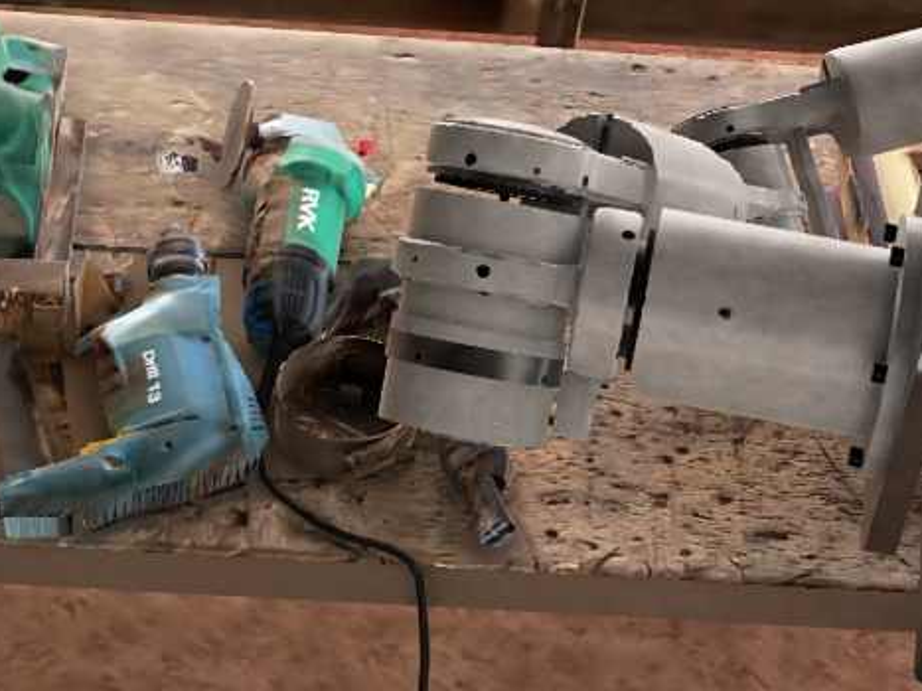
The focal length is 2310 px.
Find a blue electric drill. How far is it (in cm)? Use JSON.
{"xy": [162, 393], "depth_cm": 169.2}
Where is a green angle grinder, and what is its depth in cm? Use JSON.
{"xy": [285, 273], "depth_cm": 178.0}
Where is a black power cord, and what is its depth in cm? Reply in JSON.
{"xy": [421, 585], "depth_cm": 165.2}
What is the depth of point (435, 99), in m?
2.054
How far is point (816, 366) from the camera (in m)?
1.084
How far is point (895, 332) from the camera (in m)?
1.062
